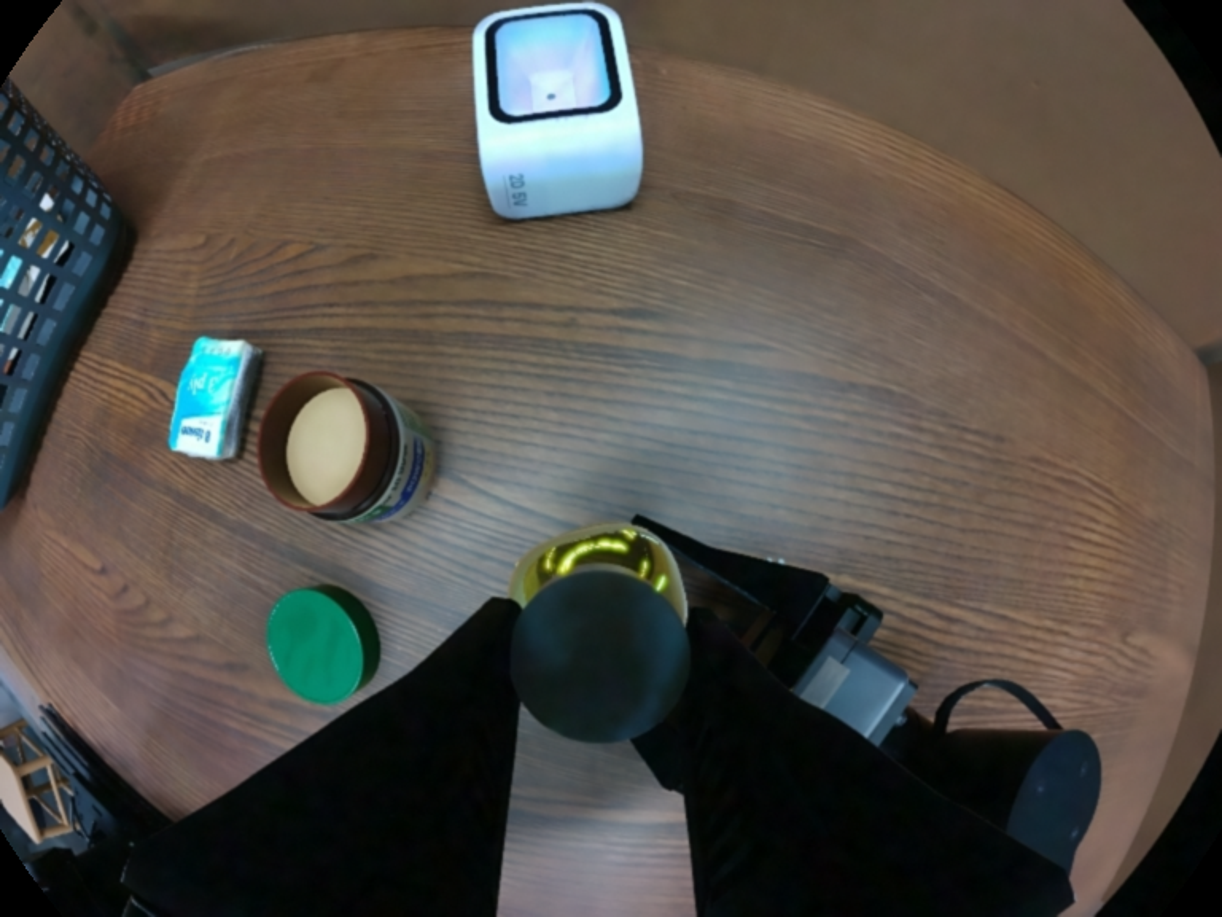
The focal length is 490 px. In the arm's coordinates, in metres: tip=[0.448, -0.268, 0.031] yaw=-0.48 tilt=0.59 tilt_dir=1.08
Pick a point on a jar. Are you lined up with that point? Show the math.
Jar: at (336, 422)
Spot straight below the gripper: (599, 623)
Offset right in the image ≈ -0.120 m
Offset up in the image ≈ 0.062 m
Image right, in the arm's axes = (cos(yaw), sin(yaw)) = (cos(-0.48), sin(-0.48)) = (0.887, -0.462)
Image up, in the arm's axes = (-sin(yaw), cos(yaw)) = (0.462, 0.887)
Move = offset right · image right + offset up · image up = -0.120 · (0.887, -0.462) + 0.062 · (0.462, 0.887) = (-0.078, 0.110) m
Goal = tip + move = (0.448, -0.268) + (-0.078, 0.110) = (0.370, -0.158) m
Length of the move = √((-0.078)² + 0.110²) = 0.135 m
Lined up (within 0.02 m)? 0.135 ≥ 0.02, so no
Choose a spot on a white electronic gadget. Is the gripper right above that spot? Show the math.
White electronic gadget: at (567, 81)
Spot straight below the gripper: (599, 623)
Offset right in the image ≈ -0.025 m
Offset up in the image ≈ 0.288 m
Image right, in the arm's axes = (cos(yaw), sin(yaw)) = (cos(-0.48), sin(-0.48)) = (0.887, -0.462)
Image up, in the arm's axes = (-sin(yaw), cos(yaw)) = (0.462, 0.887)
Move = offset right · image right + offset up · image up = -0.025 · (0.887, -0.462) + 0.288 · (0.462, 0.887) = (0.111, 0.267) m
Goal = tip + move = (0.448, -0.268) + (0.111, 0.267) = (0.559, -0.001) m
Length of the move = √(0.111² + 0.267²) = 0.289 m
Lined up (within 0.02 m)? 0.289 ≥ 0.02, so no
